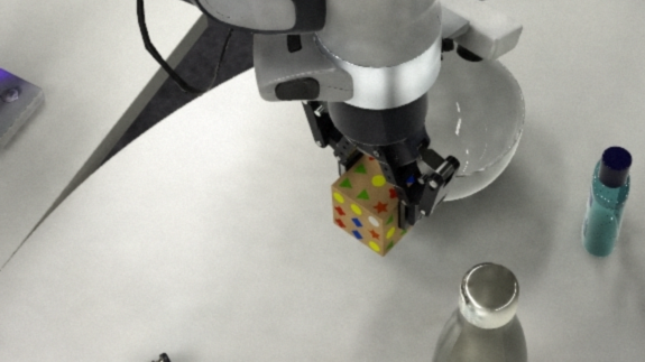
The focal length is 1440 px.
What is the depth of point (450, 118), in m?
1.313
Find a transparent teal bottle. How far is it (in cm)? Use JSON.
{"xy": [605, 201], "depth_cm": 117.3}
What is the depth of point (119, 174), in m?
1.294
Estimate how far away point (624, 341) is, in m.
1.190
